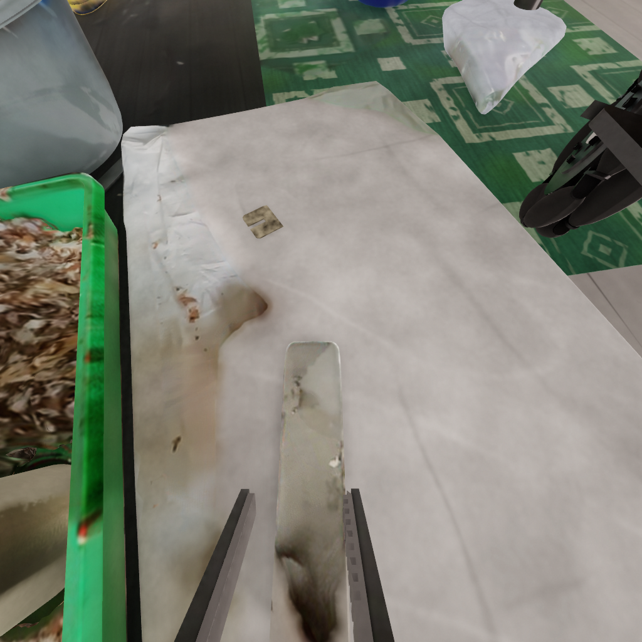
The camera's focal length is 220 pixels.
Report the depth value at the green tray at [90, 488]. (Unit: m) 0.138 metres
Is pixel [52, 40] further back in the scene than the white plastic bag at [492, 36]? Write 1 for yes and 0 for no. 0
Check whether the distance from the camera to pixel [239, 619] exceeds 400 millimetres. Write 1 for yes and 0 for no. 0
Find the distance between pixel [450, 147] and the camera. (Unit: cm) 33.9 centimetres
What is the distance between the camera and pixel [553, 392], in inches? 8.3 inches
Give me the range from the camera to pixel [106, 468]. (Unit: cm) 16.7 centimetres
